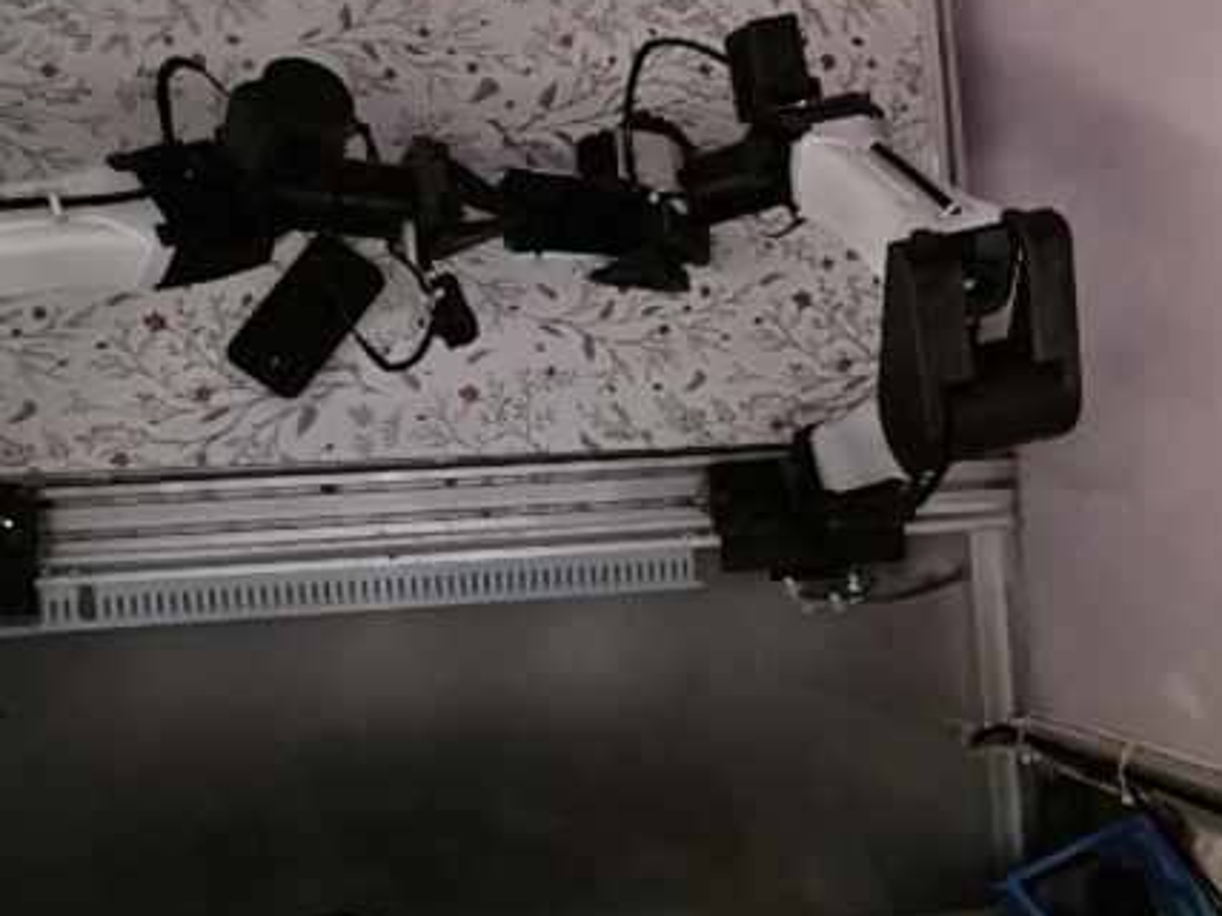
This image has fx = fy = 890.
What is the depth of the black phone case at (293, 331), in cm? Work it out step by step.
Actual size: about 15.0 cm
Edges: (256, 380), (356, 251)
Apparent size = sqrt((356 - 256)^2 + (380 - 251)^2) = 163 px
Distance from the camera = focal length * actual size / apparent size = 890 * 15.0 / 163 = 81.9 cm
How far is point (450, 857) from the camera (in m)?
0.823
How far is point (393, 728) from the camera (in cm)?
82.4
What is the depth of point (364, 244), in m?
0.844
